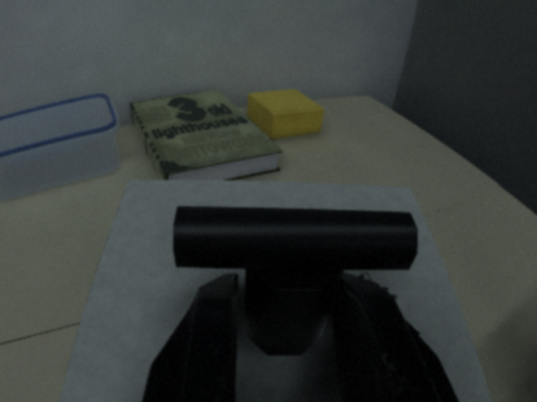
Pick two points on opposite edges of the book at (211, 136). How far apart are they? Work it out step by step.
True span ≈ 17.3 cm
Opposite edges: (144, 146), (260, 129)
Span in pixels = √((260 − 144)² + (146 − 129)²) = 117 px
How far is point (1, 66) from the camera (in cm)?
49.5
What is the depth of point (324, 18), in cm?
67.7
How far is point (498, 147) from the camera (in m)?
0.75
